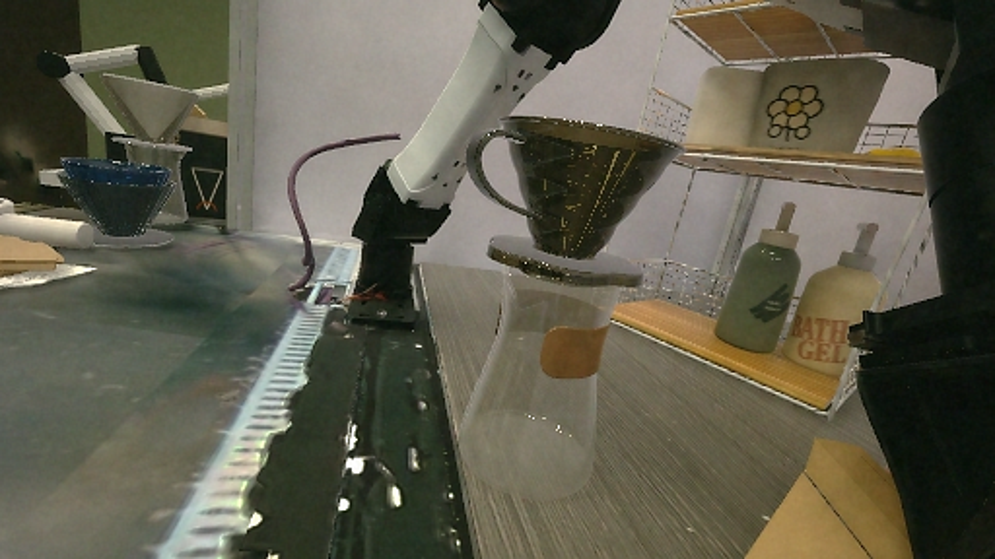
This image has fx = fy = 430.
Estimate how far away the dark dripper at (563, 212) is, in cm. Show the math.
Real size ≈ 7.6 cm
Opposite edges: (550, 279), (581, 122)
Size in the image = √((581 − 550)² + (279 − 122)²) = 160 px
Distance from the camera = focal length × real size ÷ size in the image = 430 × 7.6 ÷ 160 = 20.4 cm
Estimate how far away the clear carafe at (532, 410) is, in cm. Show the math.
Real size ≈ 12.7 cm
Opposite edges: (516, 496), (557, 281)
Size in the image = √((557 − 516)² + (496 − 281)²) = 219 px
Distance from the camera = focal length × real size ÷ size in the image = 430 × 12.7 ÷ 219 = 24.9 cm
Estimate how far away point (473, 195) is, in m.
0.838
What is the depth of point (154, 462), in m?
0.222
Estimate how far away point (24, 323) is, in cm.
33.1
